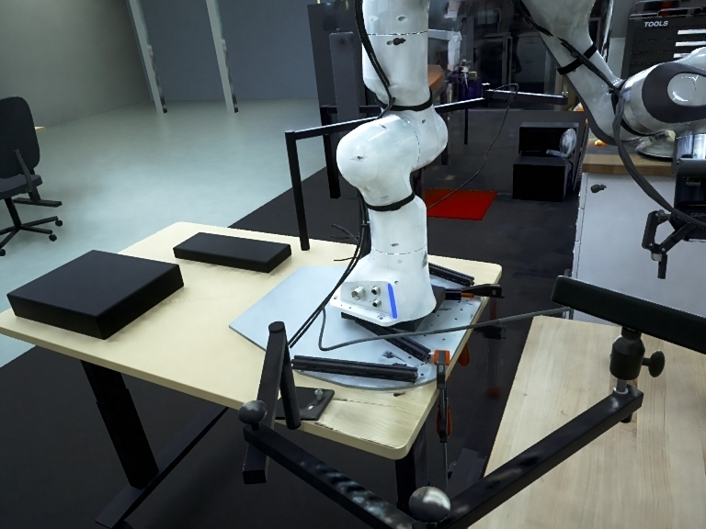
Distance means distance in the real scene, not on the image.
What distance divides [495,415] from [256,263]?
1219mm

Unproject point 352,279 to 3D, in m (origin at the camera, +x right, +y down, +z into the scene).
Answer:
(-0.001, 0.031, 1.089)

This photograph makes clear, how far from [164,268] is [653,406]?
3.577ft

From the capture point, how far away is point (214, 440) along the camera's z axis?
83.17 inches

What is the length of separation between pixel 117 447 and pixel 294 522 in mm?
611

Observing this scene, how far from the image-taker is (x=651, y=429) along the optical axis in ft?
2.677

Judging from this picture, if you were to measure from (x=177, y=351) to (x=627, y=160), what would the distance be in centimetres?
89.8

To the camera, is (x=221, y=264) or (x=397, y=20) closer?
(x=397, y=20)

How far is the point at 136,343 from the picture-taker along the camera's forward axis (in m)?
1.157

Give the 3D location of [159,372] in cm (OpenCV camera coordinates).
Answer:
(-38.4, 21.4, 105.7)

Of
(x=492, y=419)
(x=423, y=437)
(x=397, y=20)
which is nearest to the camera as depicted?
(x=397, y=20)

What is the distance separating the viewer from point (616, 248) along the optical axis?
83.21 inches

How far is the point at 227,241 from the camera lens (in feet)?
5.025

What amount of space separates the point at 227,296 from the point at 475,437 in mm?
1174

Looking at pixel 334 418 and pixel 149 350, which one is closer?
pixel 334 418

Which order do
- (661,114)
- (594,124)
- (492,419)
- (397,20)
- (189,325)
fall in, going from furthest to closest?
(492,419) > (189,325) > (594,124) > (397,20) > (661,114)

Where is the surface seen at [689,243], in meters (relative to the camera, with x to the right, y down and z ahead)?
(1.258, -0.077, 1.990)

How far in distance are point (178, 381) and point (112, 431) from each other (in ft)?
2.366

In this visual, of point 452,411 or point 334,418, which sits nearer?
point 334,418

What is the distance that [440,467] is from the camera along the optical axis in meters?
1.888

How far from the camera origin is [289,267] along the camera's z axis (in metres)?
1.432

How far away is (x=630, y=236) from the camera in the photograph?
2.072 m

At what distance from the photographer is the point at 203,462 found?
2.014 metres
